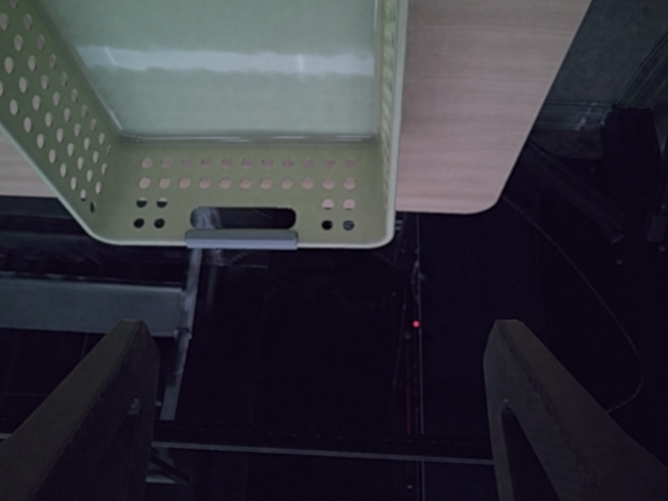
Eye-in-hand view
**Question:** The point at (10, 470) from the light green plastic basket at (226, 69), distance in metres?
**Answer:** 0.34

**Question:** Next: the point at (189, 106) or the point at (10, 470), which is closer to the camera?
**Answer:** point at (10, 470)

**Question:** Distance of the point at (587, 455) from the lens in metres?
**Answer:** 0.08

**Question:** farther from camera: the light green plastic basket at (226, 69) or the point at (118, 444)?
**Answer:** light green plastic basket at (226, 69)

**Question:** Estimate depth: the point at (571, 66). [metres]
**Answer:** 1.24

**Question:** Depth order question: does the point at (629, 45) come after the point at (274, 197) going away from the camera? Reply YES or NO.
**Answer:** YES

